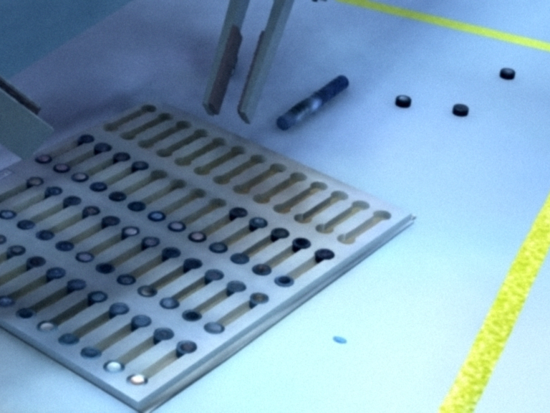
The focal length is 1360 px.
Measured from the camera, the spot at column 306, row 406 is 66.9 centimeters away.
Measured from the camera, the slotted board at column 157, row 330 is 70.1 centimeters away.
Measured from the camera, the spot at column 36, row 316 is 70.3 centimeters away.
Measured from the camera, the spot at column 213, row 406 is 66.3 centimeters away.
Measured from the camera, the spot at column 399, row 269 is 77.7 centimeters away.
Measured from the camera, the spot at column 253, row 137 is 89.7 centimeters away.
A straight line from the spot at column 306, row 406 to the spot at column 399, row 269 would be 13.6 centimeters long.
